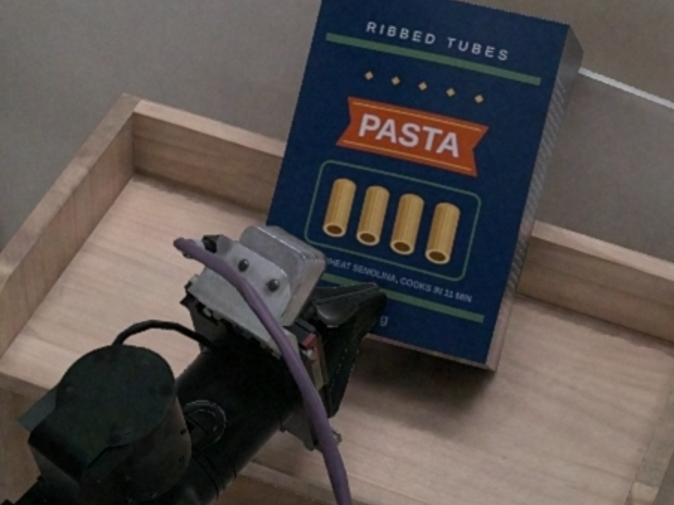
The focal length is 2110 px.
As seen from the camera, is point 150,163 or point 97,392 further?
point 150,163

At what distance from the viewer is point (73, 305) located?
1261mm

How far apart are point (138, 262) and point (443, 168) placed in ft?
0.716

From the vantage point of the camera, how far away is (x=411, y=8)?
1.195 meters

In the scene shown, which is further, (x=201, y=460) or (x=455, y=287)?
(x=455, y=287)

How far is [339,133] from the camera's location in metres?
1.197

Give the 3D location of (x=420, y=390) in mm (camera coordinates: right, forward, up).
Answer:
(49, 1224, -80)

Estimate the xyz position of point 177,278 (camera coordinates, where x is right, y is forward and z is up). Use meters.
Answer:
(-0.097, 1.280, -0.016)

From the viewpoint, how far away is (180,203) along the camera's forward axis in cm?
132.7

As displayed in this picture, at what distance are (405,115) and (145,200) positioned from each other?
21.7 centimetres

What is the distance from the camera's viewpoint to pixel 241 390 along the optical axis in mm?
1066

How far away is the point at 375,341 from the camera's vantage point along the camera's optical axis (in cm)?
125.0

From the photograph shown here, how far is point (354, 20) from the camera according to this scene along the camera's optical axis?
3.944 feet

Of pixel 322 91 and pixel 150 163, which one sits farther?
pixel 150 163

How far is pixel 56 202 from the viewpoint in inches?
49.20

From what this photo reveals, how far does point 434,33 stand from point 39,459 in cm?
35.4

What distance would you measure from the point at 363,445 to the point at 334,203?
13.8 cm
